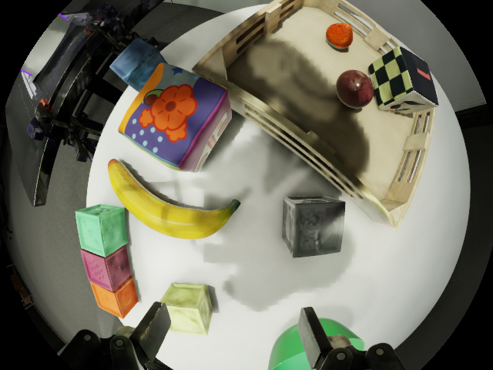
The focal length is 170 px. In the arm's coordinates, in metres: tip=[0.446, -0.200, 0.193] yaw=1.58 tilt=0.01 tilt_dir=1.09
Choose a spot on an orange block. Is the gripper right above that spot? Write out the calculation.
Orange block: at (125, 293)
Where the gripper would land: (238, 247)
Gap right in the picture ≈ -0.172 m
Gap up in the picture ≈ -0.086 m
Picture right, in the arm's axes = (cos(yaw), sin(yaw)) = (cos(1.58), sin(1.58)) = (-0.009, 1.000)
Picture up, in the arm's axes = (-sin(yaw), cos(yaw)) = (-1.000, -0.009)
Move = gap right × picture right + gap up × picture up = -0.172 × (-0.009, 1.000) + (-0.086) × (-1.000, -0.009) = (0.088, -0.171) m
Goal = tip + move = (0.446, -0.200) + (0.088, -0.171) = (0.534, -0.371) m
Distance to move = √(0.088² + (-0.171)²) = 0.192 m
Lined up (within 0.02 m)? 0.192 ≥ 0.02, so no
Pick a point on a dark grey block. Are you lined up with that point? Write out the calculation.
Dark grey block: at (316, 217)
Where the gripper would land: (238, 247)
Gap right in the picture ≈ 0.076 m
Gap up in the picture ≈ 0.049 m
Picture right, in the arm's axes = (cos(yaw), sin(yaw)) = (cos(1.58), sin(1.58)) = (-0.009, 1.000)
Picture up, in the arm's axes = (-sin(yaw), cos(yaw)) = (-1.000, -0.009)
Move = gap right × picture right + gap up × picture up = 0.076 × (-0.009, 1.000) + 0.049 × (-1.000, -0.009) = (-0.050, 0.076) m
Goal = tip + move = (0.446, -0.200) + (-0.050, 0.076) = (0.396, -0.124) m
Distance to move = √((-0.050)² + 0.076²) = 0.091 m
Lined up (within 0.02 m)? 0.091 ≥ 0.02, so no
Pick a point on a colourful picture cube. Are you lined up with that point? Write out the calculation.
Colourful picture cube: at (161, 114)
Where the gripper would land: (238, 247)
Gap right in the picture ≈ -0.059 m
Gap up in the picture ≈ 0.138 m
Picture right, in the arm's axes = (cos(yaw), sin(yaw)) = (cos(1.58), sin(1.58)) = (-0.009, 1.000)
Picture up, in the arm's axes = (-sin(yaw), cos(yaw)) = (-1.000, -0.009)
Move = gap right × picture right + gap up × picture up = -0.059 × (-0.009, 1.000) + 0.138 × (-1.000, -0.009) = (-0.137, -0.060) m
Goal = tip + move = (0.446, -0.200) + (-0.137, -0.060) = (0.309, -0.260) m
Distance to move = √((-0.137)² + (-0.060)²) = 0.150 m
Lined up (within 0.02 m)? 0.150 ≥ 0.02, so no
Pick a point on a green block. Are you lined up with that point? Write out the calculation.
Green block: at (110, 233)
Where the gripper would land: (238, 247)
Gap right in the picture ≈ -0.165 m
Gap up in the picture ≈ 0.017 m
Picture right, in the arm's axes = (cos(yaw), sin(yaw)) = (cos(1.58), sin(1.58)) = (-0.009, 1.000)
Picture up, in the arm's axes = (-sin(yaw), cos(yaw)) = (-1.000, -0.009)
Move = gap right × picture right + gap up × picture up = -0.165 × (-0.009, 1.000) + 0.017 × (-1.000, -0.009) = (-0.016, -0.165) m
Goal = tip + move = (0.446, -0.200) + (-0.016, -0.165) = (0.430, -0.365) m
Distance to move = √((-0.016)² + (-0.165)²) = 0.166 m
Lined up (within 0.02 m)? 0.166 ≥ 0.02, so no
